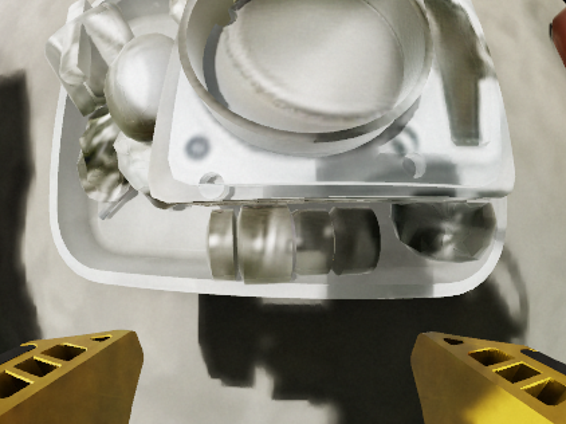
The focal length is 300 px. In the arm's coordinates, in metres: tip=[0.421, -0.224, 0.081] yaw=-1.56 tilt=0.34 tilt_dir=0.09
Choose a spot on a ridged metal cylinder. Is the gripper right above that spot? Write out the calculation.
Ridged metal cylinder: pixel (321, 246)
Spot straight below the gripper: (280, 290)
Gap right in the picture ≈ 0.018 m
Gap up in the picture ≈ 0.030 m
Picture right, in the arm's axes = (cos(yaw), sin(yaw)) = (cos(-1.56), sin(-1.56)) = (0.011, -1.000)
Picture up, in the arm's axes = (-sin(yaw), cos(yaw)) = (1.000, 0.011)
Move = gap right × picture right + gap up × picture up = 0.018 × (0.011, -1.000) + 0.030 × (1.000, 0.011) = (0.030, -0.018) m
New position = tip + move = (0.421, -0.224) + (0.030, -0.018) = (0.451, -0.242) m
Length of the move = √(0.030² + (-0.018)²) = 0.035 m
Lined up (within 0.02 m)? 0.035 ≥ 0.02, so no
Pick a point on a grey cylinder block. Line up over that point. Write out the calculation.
Grey cylinder block: pixel (299, 86)
Spot straight below the gripper: (280, 290)
Gap right in the picture ≈ 0.007 m
Gap up in the picture ≈ 0.084 m
Picture right, in the arm's axes = (cos(yaw), sin(yaw)) = (cos(-1.56), sin(-1.56)) = (0.011, -1.000)
Picture up, in the arm's axes = (-sin(yaw), cos(yaw)) = (1.000, 0.011)
Move = gap right × picture right + gap up × picture up = 0.007 × (0.011, -1.000) + 0.084 × (1.000, 0.011) = (0.084, -0.006) m
New position = tip + move = (0.421, -0.224) + (0.084, -0.006) = (0.505, -0.230) m
Length of the move = √(0.084² + (-0.006)²) = 0.084 m
Lined up before moving (within 0.02 m)? 0.084 ≥ 0.02, so no
